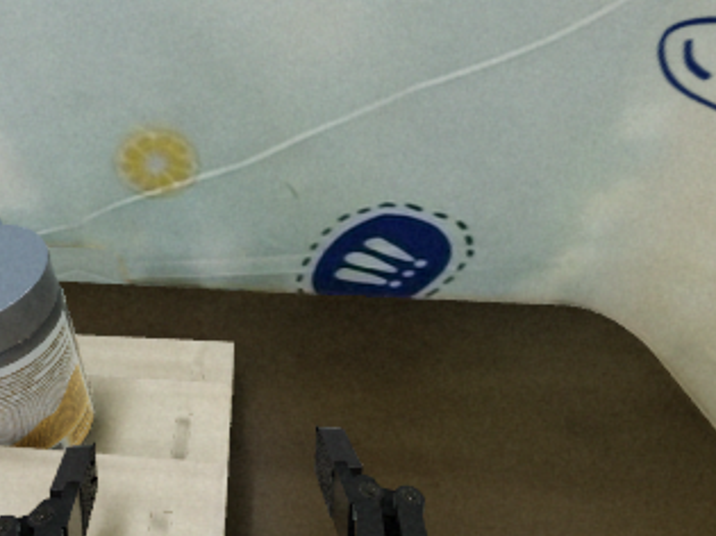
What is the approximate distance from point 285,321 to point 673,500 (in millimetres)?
254

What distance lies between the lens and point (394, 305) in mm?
435

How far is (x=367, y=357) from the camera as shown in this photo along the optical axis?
0.39 meters

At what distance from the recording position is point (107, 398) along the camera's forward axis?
224 mm

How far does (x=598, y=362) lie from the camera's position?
0.44 meters

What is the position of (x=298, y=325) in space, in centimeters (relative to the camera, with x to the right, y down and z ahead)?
(-5.8, 4.8, 39.4)

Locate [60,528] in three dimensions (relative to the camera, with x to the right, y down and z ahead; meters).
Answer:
(-0.076, 0.066, 0.109)

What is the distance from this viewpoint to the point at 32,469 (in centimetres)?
16.0

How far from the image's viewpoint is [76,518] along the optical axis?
4.67 inches

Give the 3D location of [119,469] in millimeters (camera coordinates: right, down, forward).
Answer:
(-94, 78, 170)

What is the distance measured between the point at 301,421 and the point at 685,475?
23.7cm

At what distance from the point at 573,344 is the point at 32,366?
1.331 feet

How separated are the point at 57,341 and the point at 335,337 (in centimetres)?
25.4

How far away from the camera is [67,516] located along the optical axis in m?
0.11

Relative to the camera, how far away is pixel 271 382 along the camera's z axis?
351mm

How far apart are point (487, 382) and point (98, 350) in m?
0.28

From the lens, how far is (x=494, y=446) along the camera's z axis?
0.36 metres

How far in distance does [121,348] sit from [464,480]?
0.759ft
